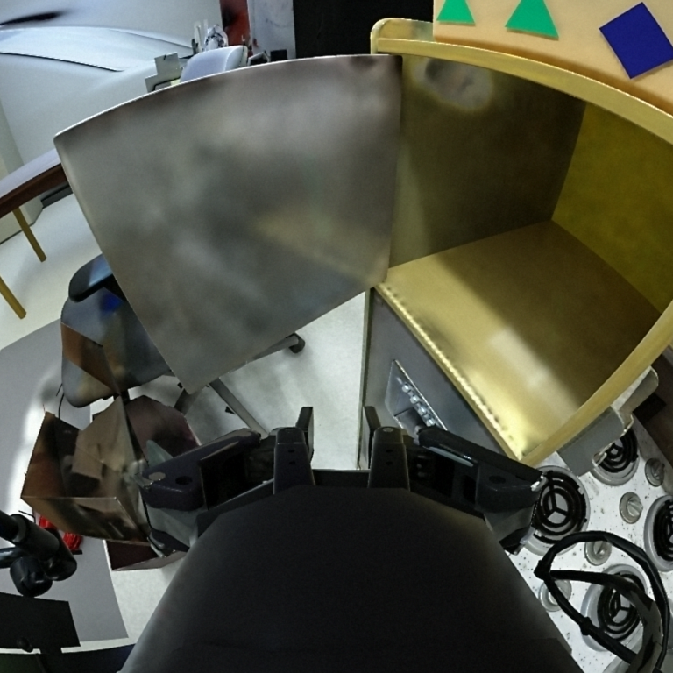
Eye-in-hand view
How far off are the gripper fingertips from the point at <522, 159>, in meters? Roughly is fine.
It's 0.41 meters.
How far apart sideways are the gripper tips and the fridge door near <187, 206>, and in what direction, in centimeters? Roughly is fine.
9 centimeters left, roughly.
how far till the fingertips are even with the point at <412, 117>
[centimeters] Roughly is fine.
10 centimeters along the approach axis.
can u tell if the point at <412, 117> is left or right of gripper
Going by the photo, right.
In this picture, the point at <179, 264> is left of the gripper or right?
My answer: left.
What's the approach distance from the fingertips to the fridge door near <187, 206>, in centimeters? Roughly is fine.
1 centimeter in the pointing direction.
